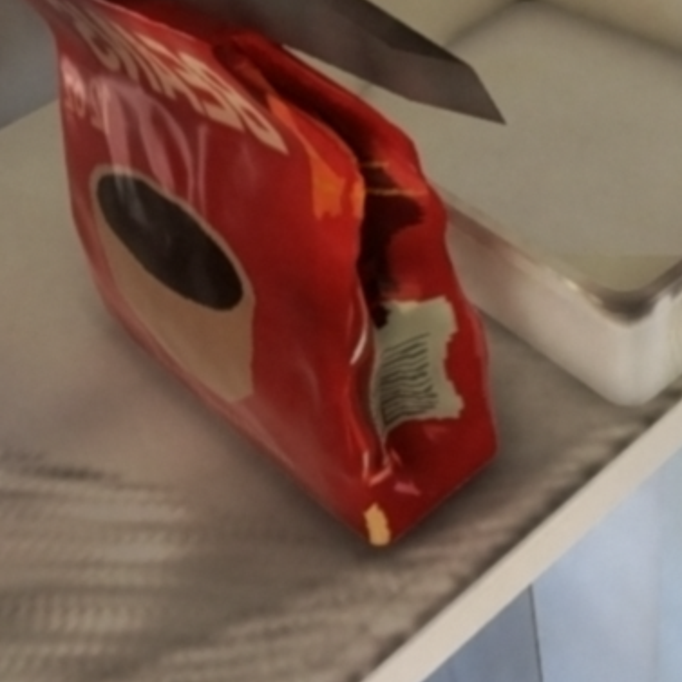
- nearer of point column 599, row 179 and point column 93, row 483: Point column 93, row 483
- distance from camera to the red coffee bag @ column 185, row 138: 0.263 m
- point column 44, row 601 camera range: 0.292 m
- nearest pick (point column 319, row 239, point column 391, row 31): Point column 391, row 31
